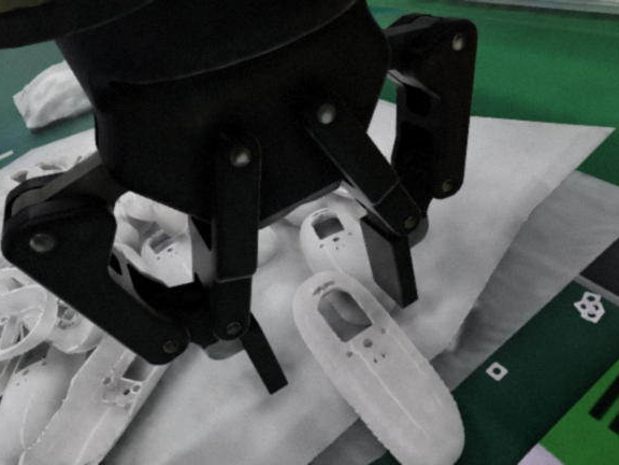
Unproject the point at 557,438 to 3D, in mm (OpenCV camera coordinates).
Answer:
(91, 75, 164)

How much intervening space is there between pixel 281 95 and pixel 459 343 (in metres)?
0.15

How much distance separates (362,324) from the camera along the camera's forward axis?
218 mm

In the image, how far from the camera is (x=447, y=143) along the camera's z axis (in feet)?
0.50

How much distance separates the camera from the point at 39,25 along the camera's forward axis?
29 millimetres

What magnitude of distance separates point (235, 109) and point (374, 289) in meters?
0.13

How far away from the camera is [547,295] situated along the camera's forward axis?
212 mm

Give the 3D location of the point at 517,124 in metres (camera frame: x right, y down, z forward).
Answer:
(0.142, -0.074, 0.306)

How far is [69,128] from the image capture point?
0.63 m

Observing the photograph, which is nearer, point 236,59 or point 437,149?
point 236,59

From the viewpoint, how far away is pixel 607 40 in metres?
0.43

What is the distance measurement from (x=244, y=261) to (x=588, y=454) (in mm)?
139

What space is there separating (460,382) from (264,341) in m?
0.09

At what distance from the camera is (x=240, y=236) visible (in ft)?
0.41

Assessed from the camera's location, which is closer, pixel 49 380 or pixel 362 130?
pixel 362 130

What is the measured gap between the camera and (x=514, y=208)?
246 millimetres

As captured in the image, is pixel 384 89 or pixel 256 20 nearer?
pixel 256 20
